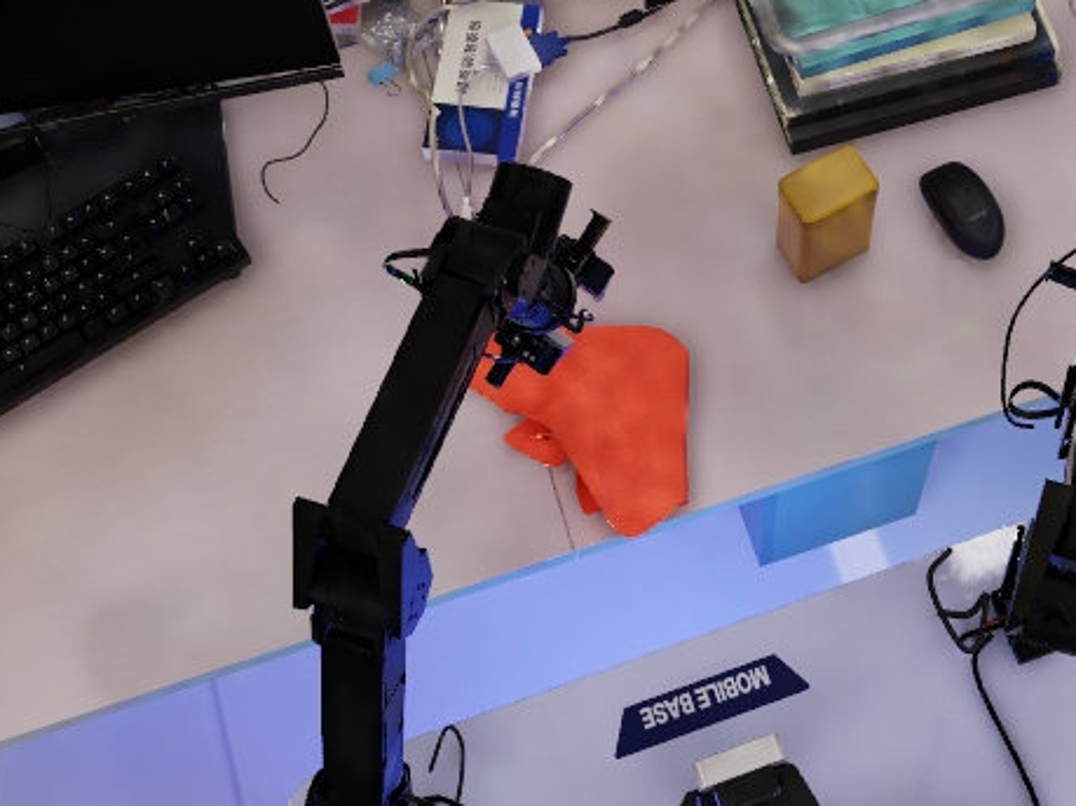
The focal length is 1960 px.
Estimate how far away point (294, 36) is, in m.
1.657
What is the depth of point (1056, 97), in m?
2.007
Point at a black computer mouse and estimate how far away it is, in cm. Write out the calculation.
Position in the image: (974, 205)
Edge pixels: (937, 166), (996, 254)
Apparent size = sqrt((996 - 937)**2 + (254 - 166)**2) = 106 px
Actual size ~ 10.8 cm
Depth = focal length * actual size / apparent size = 1960 * 10.8 / 106 = 199.7 cm
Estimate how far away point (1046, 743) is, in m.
1.711
